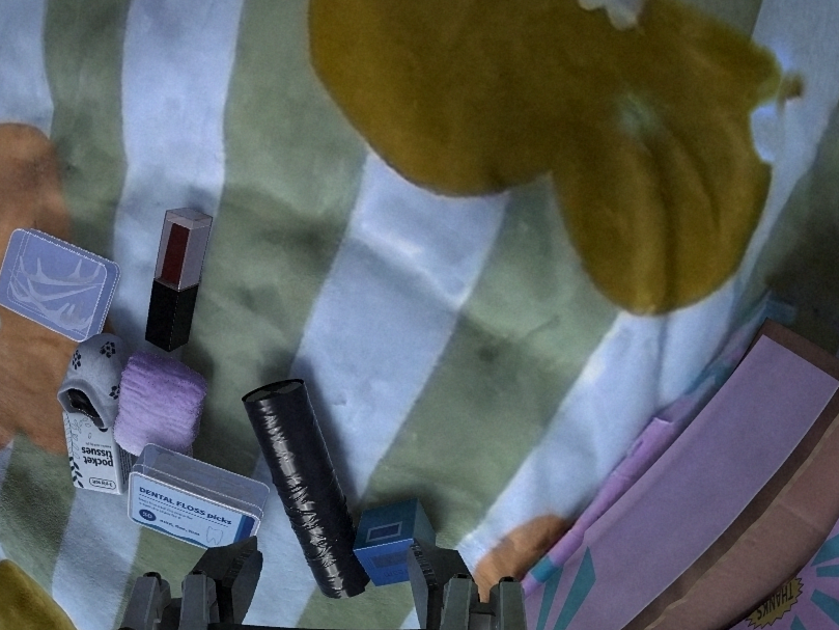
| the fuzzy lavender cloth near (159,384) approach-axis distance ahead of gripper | 88 mm |
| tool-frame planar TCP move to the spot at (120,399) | left: 138 mm, then up: 50 mm |
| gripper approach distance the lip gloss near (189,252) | 65 mm |
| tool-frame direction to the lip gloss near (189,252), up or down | up |
